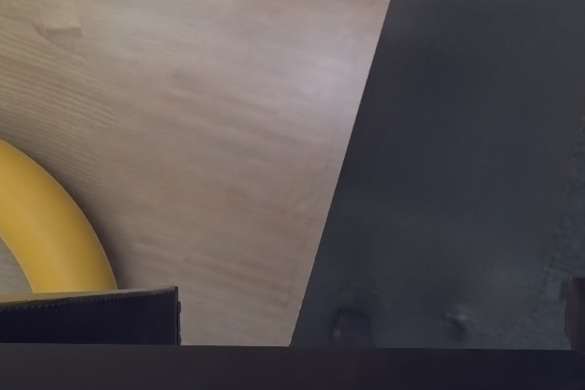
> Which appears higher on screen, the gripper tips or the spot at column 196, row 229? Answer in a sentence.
In the 2D image, the spot at column 196, row 229 appears higher than the gripper tips.
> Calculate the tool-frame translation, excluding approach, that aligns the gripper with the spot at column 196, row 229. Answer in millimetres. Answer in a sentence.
The gripper should go 89 mm to the left and 46 mm down.
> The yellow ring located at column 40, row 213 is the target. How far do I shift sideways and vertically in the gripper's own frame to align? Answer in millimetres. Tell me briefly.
Move 163 mm to the left and 27 mm down.
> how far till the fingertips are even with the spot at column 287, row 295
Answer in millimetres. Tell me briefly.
The spot at column 287, row 295: 196 mm.
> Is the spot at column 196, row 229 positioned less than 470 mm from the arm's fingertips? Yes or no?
yes
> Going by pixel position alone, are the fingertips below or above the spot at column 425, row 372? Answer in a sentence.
The fingertips appear above the spot at column 425, row 372 in the photo.
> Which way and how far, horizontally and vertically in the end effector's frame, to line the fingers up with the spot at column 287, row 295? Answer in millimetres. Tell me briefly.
It's 35 mm to the left and 84 mm down.
